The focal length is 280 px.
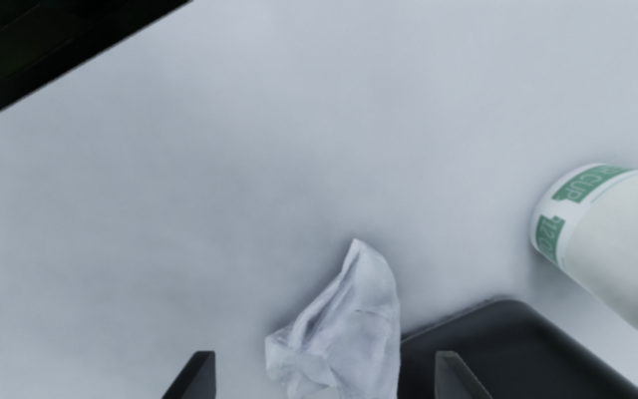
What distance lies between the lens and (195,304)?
0.468 feet

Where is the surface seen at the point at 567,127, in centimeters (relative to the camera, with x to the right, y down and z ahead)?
(12.3, -3.6, 13.9)

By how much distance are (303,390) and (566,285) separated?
0.183m

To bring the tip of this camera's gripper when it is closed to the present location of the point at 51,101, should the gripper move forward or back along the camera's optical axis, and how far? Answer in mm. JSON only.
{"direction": "back", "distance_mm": 24}

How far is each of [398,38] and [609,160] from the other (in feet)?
0.456

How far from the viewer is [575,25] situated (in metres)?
0.120

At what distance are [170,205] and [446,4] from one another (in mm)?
137

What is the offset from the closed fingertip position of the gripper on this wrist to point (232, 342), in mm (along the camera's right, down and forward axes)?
(-50, 13, 34)

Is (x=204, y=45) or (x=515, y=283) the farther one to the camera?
(x=515, y=283)

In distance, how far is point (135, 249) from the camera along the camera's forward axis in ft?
0.412

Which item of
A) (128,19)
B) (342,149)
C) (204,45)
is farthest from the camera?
(128,19)

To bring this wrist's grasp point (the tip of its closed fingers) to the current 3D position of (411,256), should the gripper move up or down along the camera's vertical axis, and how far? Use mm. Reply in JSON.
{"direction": "up", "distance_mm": 35}

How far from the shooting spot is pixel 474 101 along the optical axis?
0.412 feet

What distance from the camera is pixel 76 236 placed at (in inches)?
4.68

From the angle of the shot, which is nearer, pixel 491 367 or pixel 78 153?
pixel 78 153

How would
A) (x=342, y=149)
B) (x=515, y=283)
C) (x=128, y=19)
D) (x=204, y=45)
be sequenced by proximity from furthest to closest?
(x=128, y=19) > (x=515, y=283) > (x=342, y=149) > (x=204, y=45)

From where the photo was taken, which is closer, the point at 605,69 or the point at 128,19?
the point at 605,69

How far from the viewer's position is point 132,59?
0.098m

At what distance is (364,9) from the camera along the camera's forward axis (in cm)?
10.4

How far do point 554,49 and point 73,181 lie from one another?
0.207m

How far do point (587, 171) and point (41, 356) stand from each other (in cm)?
28.9

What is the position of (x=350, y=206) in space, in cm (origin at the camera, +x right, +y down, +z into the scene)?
(1.5, 0.4, 13.6)

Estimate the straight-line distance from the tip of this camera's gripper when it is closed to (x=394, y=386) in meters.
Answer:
0.040

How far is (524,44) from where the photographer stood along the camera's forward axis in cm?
11.9

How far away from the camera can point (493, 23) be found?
0.374 ft

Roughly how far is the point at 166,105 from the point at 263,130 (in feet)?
0.119

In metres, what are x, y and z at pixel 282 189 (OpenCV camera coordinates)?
(-0.016, -0.005, 0.126)
